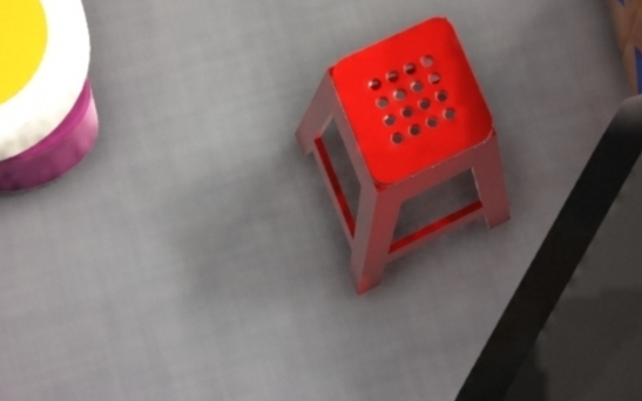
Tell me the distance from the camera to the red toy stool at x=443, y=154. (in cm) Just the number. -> 37.3
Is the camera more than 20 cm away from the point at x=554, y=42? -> Yes
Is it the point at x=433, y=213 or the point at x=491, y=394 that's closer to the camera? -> point at x=491, y=394
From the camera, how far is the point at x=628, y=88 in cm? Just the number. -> 42.2
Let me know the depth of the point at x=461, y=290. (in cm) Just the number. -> 40.6
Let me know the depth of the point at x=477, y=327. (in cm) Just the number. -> 40.3
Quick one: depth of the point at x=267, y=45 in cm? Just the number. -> 42.5
